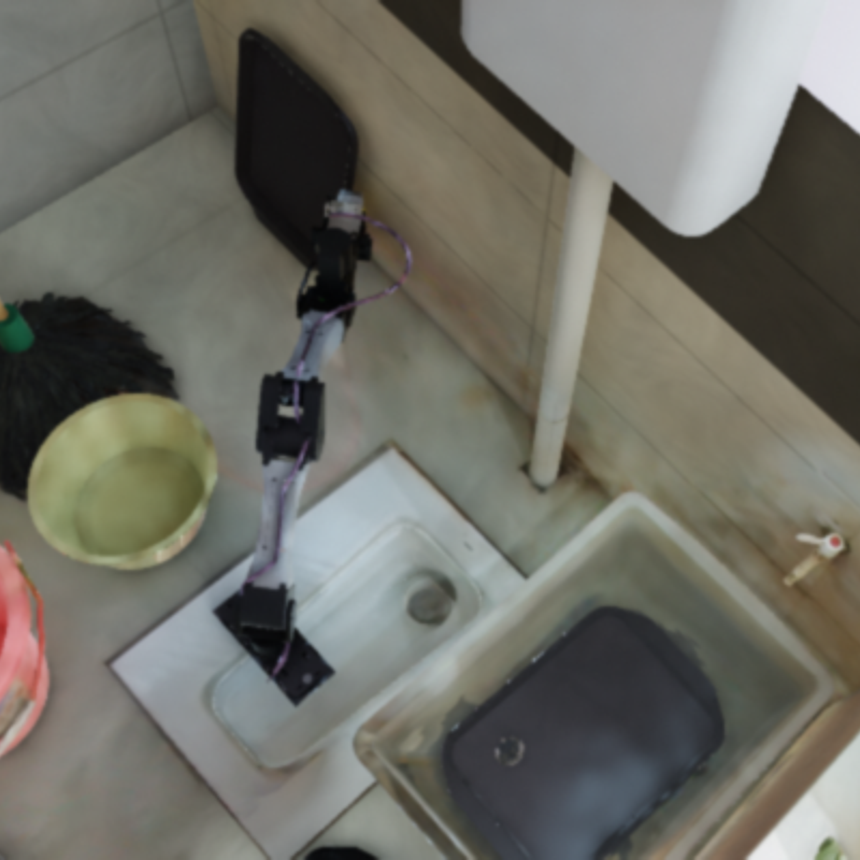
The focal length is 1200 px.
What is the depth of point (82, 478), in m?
2.023
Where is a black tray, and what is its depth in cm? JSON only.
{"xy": [276, 123], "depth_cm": 214.2}
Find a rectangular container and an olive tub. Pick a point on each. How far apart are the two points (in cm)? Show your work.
Rectangular container: at (603, 695), depth ≈ 186.8 cm
Olive tub: at (149, 486), depth ≈ 205.3 cm
Gap in the image plane ≈ 83.6 cm
Depth gap = 205.3 - 186.8 = 18.5 cm
Straight-line distance = sqrt(gap in the image plane^2 + depth gap^2) = sqrt(83.6^2 + 18.5^2) = 85.6 cm
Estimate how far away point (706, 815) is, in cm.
174.6
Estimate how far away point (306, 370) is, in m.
1.822
